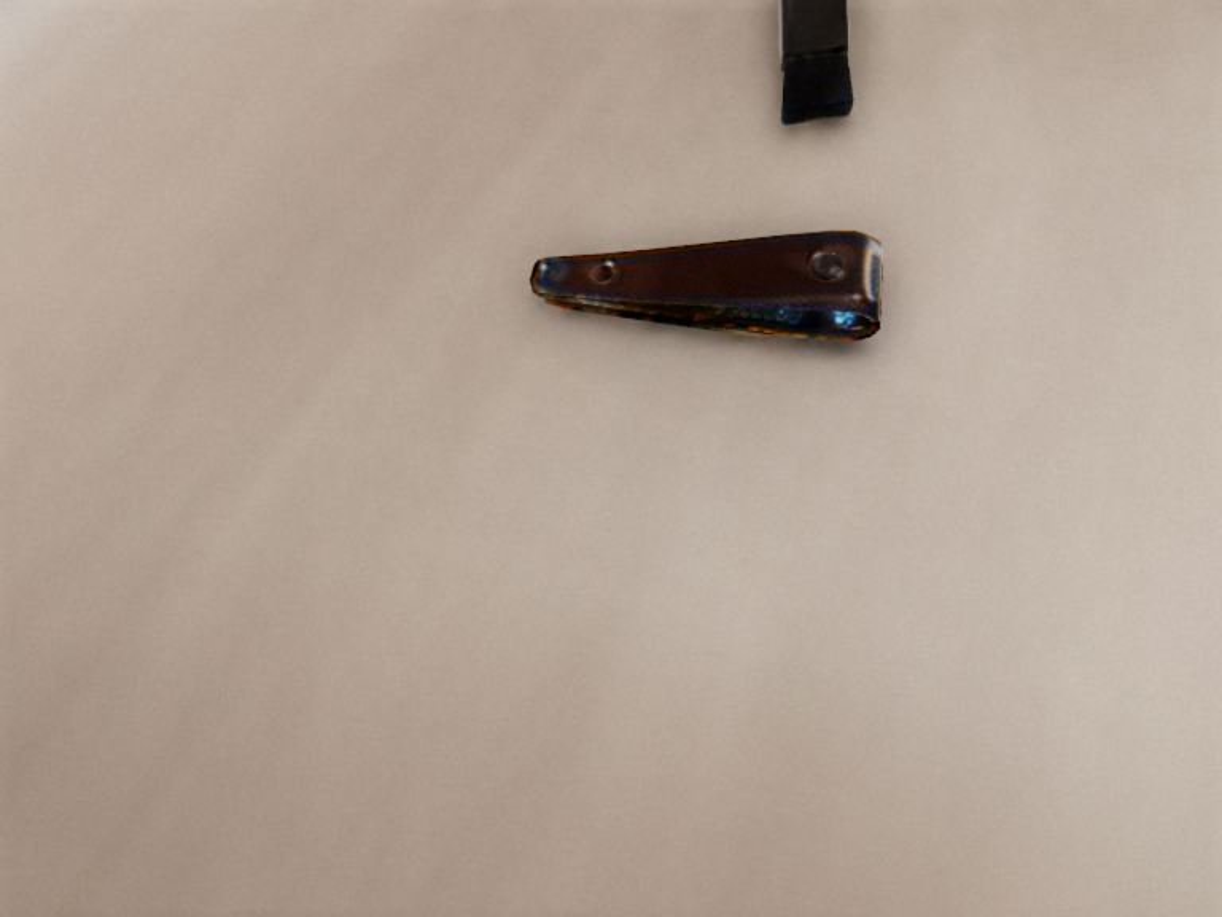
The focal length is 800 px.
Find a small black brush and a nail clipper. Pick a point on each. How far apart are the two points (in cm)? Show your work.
Small black brush: at (818, 50), depth: about 13.8 cm
Nail clipper: at (818, 268), depth: about 10.8 cm
Gap across the image: about 4.5 cm
Depth gap = 13.8 - 10.8 = 3.0 cm
Total distance = sqrt(gap across the image^2 + depth gap^2) = sqrt(4.5^2 + 3.0^2) = 5.4 cm
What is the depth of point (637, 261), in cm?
11.8
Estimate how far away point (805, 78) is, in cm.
13.6
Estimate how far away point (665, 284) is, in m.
0.12
